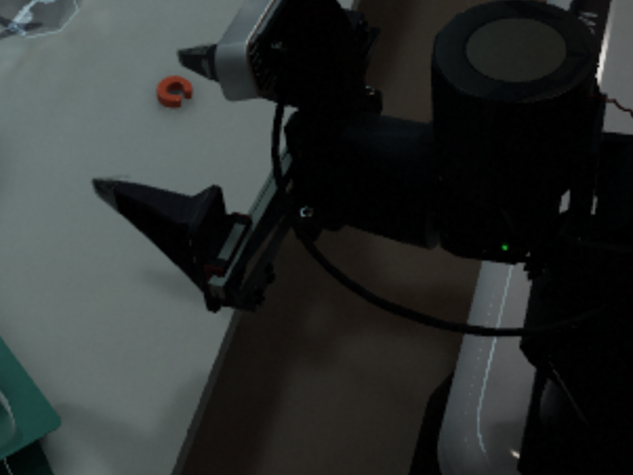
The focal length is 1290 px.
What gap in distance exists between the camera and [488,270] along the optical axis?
0.77m

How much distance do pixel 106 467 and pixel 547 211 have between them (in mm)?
265

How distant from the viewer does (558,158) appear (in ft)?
1.69

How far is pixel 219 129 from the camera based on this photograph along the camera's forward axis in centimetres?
81.3

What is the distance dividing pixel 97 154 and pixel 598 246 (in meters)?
0.36

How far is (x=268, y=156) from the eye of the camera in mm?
801

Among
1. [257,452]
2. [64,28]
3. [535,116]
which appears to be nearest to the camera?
[535,116]

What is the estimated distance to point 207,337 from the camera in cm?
70.9

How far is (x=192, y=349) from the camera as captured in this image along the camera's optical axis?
27.66 inches

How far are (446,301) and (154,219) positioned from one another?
3.679 feet

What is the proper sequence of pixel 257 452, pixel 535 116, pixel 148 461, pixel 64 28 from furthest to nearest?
pixel 257 452 → pixel 64 28 → pixel 148 461 → pixel 535 116

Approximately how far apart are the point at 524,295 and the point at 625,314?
16.3cm

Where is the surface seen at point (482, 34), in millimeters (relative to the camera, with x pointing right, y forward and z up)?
(65, 513, 80)

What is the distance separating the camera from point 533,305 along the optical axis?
1.963 ft

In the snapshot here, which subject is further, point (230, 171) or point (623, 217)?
point (230, 171)

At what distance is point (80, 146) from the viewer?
31.27 inches

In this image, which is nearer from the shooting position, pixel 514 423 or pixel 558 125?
pixel 558 125

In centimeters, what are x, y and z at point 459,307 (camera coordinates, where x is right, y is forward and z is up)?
(18.4, 168.3, -9.1)

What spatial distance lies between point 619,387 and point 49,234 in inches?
13.45

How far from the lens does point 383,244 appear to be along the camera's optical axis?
1.74m

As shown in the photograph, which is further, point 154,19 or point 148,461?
point 154,19

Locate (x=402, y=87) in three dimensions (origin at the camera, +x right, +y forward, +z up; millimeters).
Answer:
(129, 1944, 225)

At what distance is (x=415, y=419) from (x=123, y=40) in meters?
0.83
